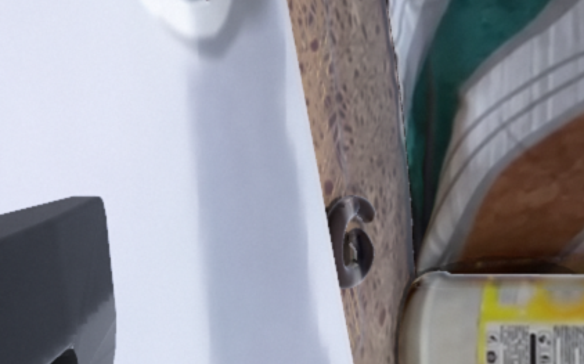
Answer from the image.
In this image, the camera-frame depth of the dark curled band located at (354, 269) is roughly 48 centimeters.
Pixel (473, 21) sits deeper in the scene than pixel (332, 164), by 9 centimeters.
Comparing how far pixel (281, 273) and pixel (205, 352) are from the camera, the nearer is pixel (205, 352).
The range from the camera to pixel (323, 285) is 34 centimeters.
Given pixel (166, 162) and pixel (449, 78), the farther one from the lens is pixel (449, 78).
